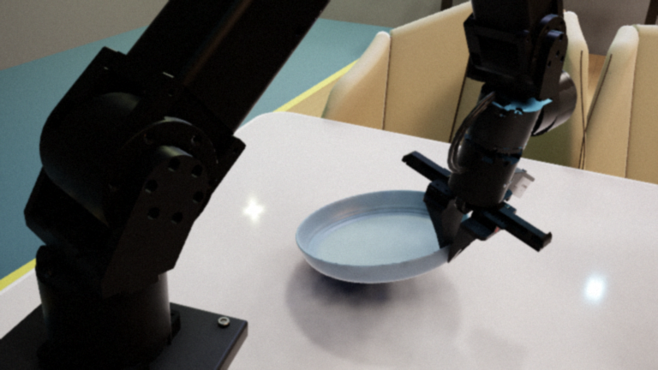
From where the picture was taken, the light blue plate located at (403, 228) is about seven hundred eighty-five millimetres away.
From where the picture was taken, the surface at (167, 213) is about two hundred seventy-four millimetres away.
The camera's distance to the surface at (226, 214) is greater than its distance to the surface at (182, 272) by one hundred twenty-seven millimetres.
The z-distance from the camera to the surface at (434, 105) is one thousand three hundred sixty-three millimetres.
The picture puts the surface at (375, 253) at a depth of seven hundred thirty-three millimetres.
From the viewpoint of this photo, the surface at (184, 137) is two hundred seventy-seven millimetres away.
